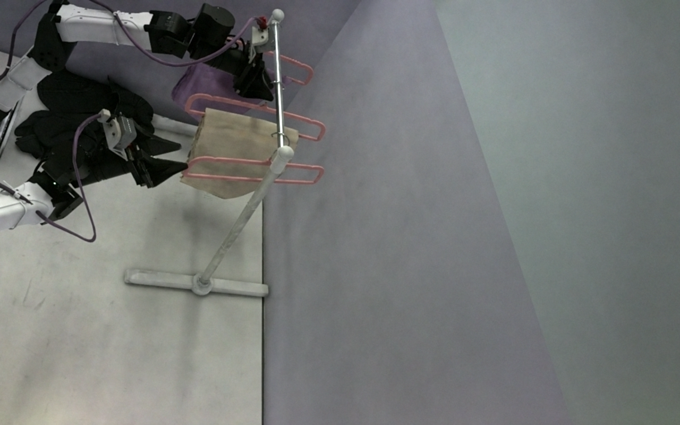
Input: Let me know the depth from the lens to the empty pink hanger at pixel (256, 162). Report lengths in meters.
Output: 1.17 m
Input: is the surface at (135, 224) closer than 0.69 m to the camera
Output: no
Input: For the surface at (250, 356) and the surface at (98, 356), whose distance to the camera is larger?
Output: the surface at (250, 356)
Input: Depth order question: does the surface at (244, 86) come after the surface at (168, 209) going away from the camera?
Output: no
